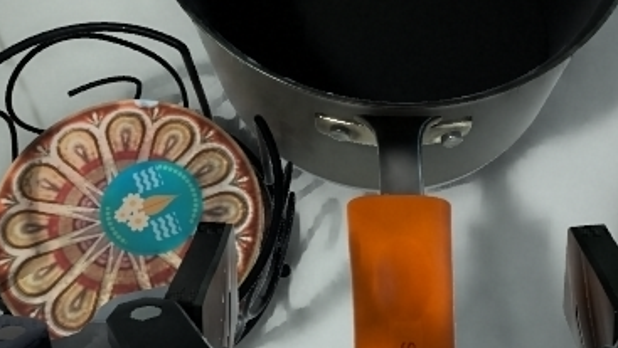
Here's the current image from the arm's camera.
Operator: Which sits further from the lens, the spot at (431, 212) or the spot at (522, 163)?
Robot: My answer is the spot at (522, 163).
Operator: Camera-to-spot at (120, 195) range (cm)? No need to be exact.
Robot: About 35 centimetres.
Operator: what is distance of the spot at (327, 121) to the camera
(in cm) No need to be exact.
Robot: Close to 29 centimetres.
